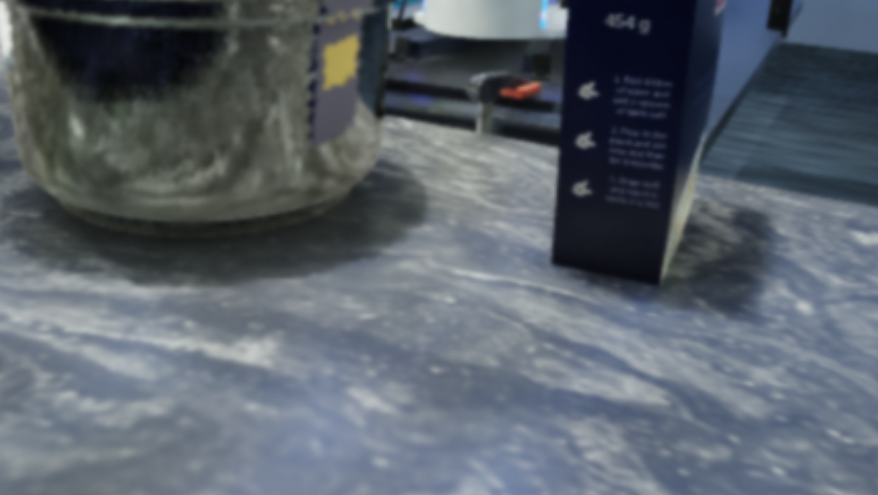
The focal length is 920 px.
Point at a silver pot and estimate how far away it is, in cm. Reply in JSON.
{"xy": [124, 40], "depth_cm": 32.3}
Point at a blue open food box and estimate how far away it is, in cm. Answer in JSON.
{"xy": [656, 60], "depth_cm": 31.9}
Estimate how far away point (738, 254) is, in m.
0.373
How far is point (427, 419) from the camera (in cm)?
25.5
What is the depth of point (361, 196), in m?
0.417
